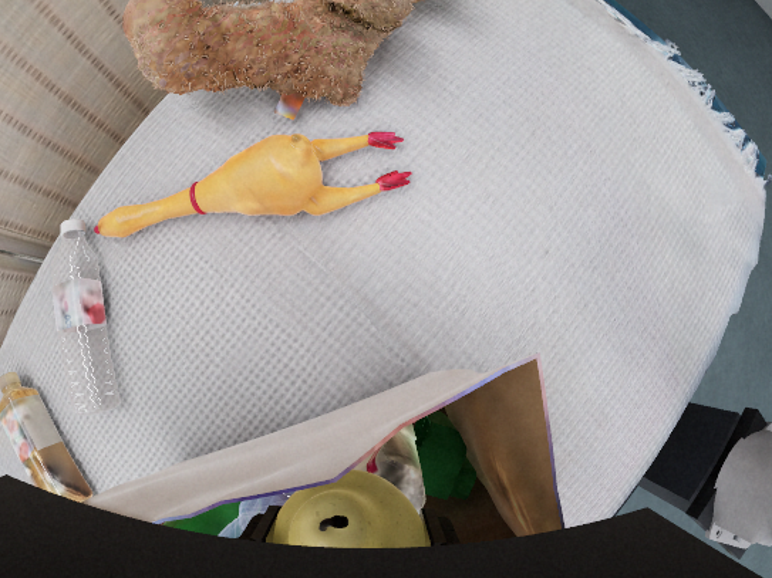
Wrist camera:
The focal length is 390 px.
how much left or right till im lined up with the clear bottle seen at 73,300
I need it in cm. Number only. Positive means right. -> -28.5
how much left or right till im lined up with the brown plush toy seen at 314,63
I need it in cm. Number only. Count right as positive. -> -3.8
how much left or right till im lined up with the amber tea bottle seen at 40,456
I need it in cm. Number only. Positive means right. -> -35.4
how much left or right till im lined up with the orange rubber chicken seen at 289,161
I need it in cm. Number only. Count right as positive. -> -5.8
Vertically, in the gripper's view, how far is the brown plush toy seen at 314,63 from the jaws' center line (cm)? Number only. Count up as positive. -> 32.2
